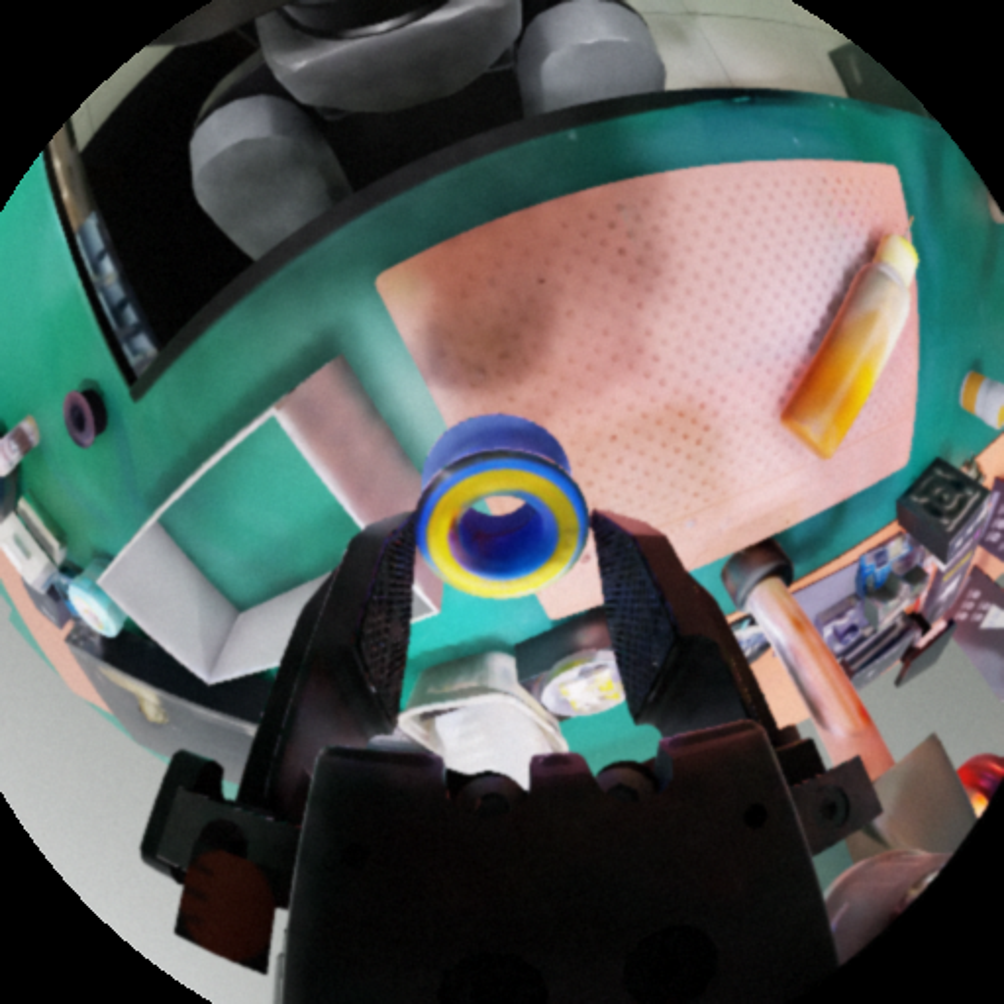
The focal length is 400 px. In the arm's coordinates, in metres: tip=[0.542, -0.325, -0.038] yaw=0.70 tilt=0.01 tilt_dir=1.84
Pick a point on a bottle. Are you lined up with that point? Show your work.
Bottle: at (863, 320)
Spot straight below the gripper: (494, 431)
Offset right in the image: about 0.151 m
Offset up in the image: about 0.069 m
Image right, in the arm's axes = (cos(yaw), sin(yaw)) = (cos(0.70), sin(0.70)) = (0.765, 0.644)
Image up, in the arm's axes = (-sin(yaw), cos(yaw)) = (-0.644, 0.765)
Move = offset right * image right + offset up * image up = 0.151 * (0.765, 0.644) + 0.069 * (-0.644, 0.765) = (0.071, 0.150) m
Target = tip + move = (0.542, -0.325) + (0.071, 0.150) = (0.613, -0.175) m
Length of the move = sqrt(0.071^2 + 0.150^2) = 0.166 m
Lined up (within 0.02 m)? 0.166 >= 0.02, so no
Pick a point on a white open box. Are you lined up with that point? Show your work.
White open box: at (151, 597)
Spot straight below the gripper: (494, 431)
Offset right in the image: about -0.191 m
Offset up in the image: about -0.071 m
Image right, in the arm's axes = (cos(yaw), sin(yaw)) = (cos(0.70), sin(0.70)) = (0.765, 0.644)
Image up, in the arm's axes = (-sin(yaw), cos(yaw)) = (-0.644, 0.765)
Move = offset right * image right + offset up * image up = -0.191 * (0.765, 0.644) + (-0.071) * (-0.644, 0.765) = (-0.100, -0.177) m
Target = tip + move = (0.542, -0.325) + (-0.100, -0.177) = (0.442, -0.502) m
Length of the move = sqrt((-0.100)^2 + (-0.177)^2) = 0.203 m
Lined up (within 0.02 m)? 0.203 >= 0.02, so no
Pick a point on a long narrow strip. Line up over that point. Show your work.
Long narrow strip: at (136, 338)
Spot straight below the gripper: (494, 431)
Offset right in the image: about -0.180 m
Offset up in the image: about 0.059 m
Image right, in the arm's axes = (cos(yaw), sin(yaw)) = (cos(0.70), sin(0.70)) = (0.765, 0.644)
Image up, in the arm's axes = (-sin(yaw), cos(yaw)) = (-0.644, 0.765)
Move = offset right * image right + offset up * image up = -0.180 * (0.765, 0.644) + 0.059 * (-0.644, 0.765) = (-0.176, -0.071) m
Target = tip + move = (0.542, -0.325) + (-0.176, -0.071) = (0.366, -0.396) m
Length of the move = sqrt((-0.176)^2 + (-0.071)^2) = 0.190 m
Lined up before the move (within 0.02 m)? 0.190 >= 0.02, so no
